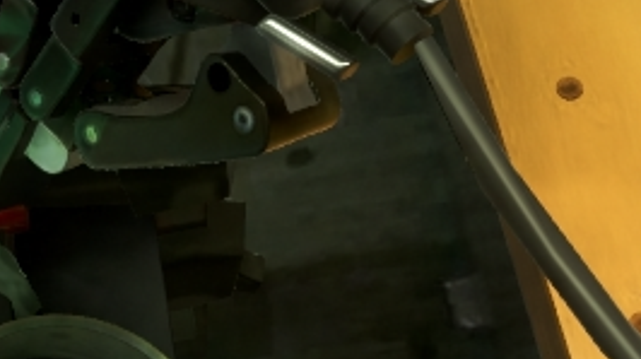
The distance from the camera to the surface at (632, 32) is 0.47 m.
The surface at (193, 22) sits 0.31 m from the camera.
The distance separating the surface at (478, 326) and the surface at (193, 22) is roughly 1.06 m.
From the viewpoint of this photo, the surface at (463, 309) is 1.35 m away.
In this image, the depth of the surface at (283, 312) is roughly 1.34 m.
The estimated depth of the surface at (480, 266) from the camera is 1.37 m.
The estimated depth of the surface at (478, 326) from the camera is 1.34 m.
